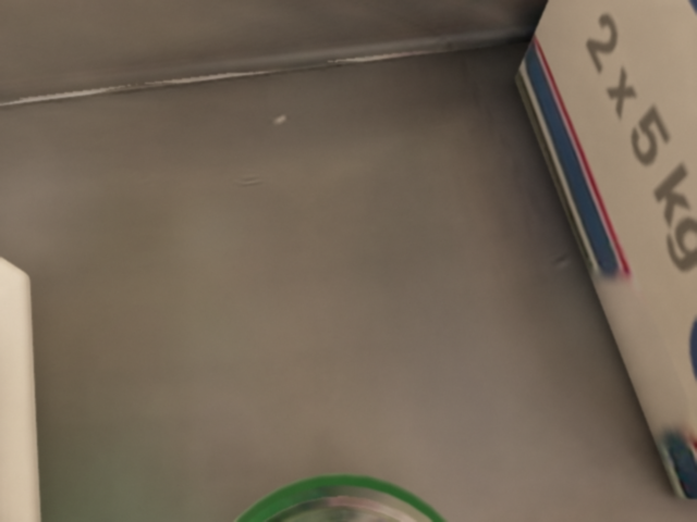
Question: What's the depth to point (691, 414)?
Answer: 8.2 in

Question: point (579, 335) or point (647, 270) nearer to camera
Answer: Point (647, 270)

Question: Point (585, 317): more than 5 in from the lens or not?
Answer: Yes

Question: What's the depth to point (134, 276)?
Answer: 10.4 in

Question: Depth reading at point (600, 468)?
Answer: 9.1 in

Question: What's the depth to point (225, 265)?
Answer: 10.5 in

